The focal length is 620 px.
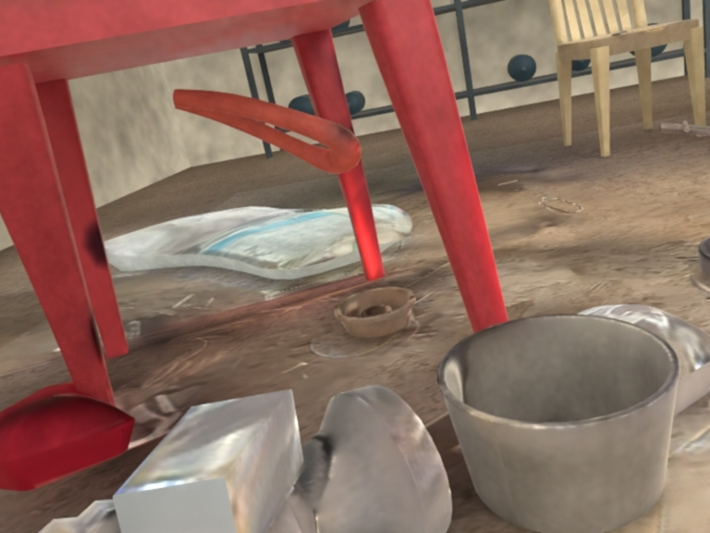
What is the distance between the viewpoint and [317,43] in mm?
1239

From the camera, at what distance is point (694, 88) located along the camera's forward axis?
213.4cm

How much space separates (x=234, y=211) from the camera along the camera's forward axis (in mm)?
2027

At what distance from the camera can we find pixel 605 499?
22.21 inches

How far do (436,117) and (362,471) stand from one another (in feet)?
1.60

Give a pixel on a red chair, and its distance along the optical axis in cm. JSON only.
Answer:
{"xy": [53, 196], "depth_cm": 78.0}

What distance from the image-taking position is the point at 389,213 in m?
1.71

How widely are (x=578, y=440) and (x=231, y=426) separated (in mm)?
295

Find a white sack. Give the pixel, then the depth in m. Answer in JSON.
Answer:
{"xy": [245, 232], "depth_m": 1.750}

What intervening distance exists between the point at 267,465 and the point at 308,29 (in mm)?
897

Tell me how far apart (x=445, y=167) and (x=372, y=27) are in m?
0.21

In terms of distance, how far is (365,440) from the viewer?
0.55 meters

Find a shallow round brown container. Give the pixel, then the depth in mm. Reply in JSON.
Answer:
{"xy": [383, 316], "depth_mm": 1067}

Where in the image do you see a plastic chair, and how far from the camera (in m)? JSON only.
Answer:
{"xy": [694, 41], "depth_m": 2.078}

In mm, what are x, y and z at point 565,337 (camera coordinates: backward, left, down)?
(-736, -250, 84)

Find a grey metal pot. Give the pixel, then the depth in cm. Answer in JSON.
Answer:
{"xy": [566, 457], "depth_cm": 54.4}

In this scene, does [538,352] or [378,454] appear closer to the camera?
[378,454]

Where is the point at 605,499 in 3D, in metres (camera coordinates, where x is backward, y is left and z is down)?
(-0.564, -0.228, 0.212)

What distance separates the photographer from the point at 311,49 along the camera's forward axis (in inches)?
48.71

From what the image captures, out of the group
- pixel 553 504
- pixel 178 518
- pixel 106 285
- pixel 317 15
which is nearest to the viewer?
pixel 178 518

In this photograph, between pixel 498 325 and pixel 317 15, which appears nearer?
pixel 498 325

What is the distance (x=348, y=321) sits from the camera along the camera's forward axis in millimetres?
1086
